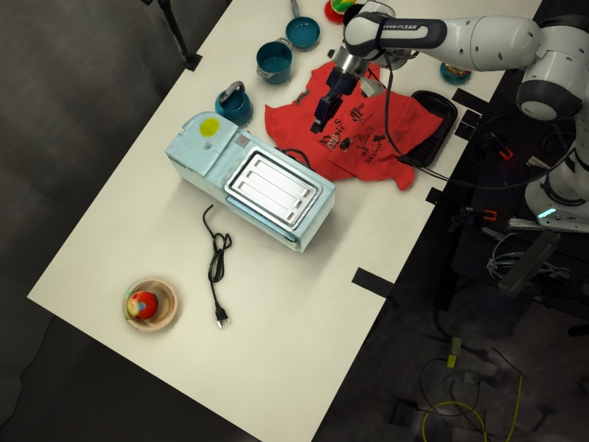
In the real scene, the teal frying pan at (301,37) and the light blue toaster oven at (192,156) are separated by 62 centimetres, point to point.
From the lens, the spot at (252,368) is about 155 centimetres away.
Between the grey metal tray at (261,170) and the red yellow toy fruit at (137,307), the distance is 51 centimetres.
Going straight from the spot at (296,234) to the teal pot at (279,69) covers 65 centimetres.
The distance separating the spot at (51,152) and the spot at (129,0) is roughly 55 centimetres.
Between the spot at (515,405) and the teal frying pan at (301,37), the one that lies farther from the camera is the spot at (515,405).
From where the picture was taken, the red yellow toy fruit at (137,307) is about 153 centimetres away.
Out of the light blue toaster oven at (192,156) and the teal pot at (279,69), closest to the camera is the light blue toaster oven.
